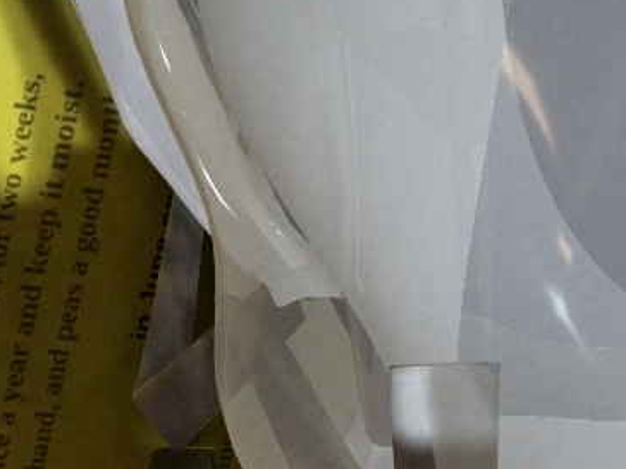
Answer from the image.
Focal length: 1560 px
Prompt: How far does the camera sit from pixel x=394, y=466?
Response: 12.4 centimetres

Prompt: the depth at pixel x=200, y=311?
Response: 18.3 centimetres

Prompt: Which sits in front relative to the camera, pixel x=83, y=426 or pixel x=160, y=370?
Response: Pixel x=160, y=370

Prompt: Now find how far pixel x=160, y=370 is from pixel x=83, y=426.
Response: 3.2 centimetres

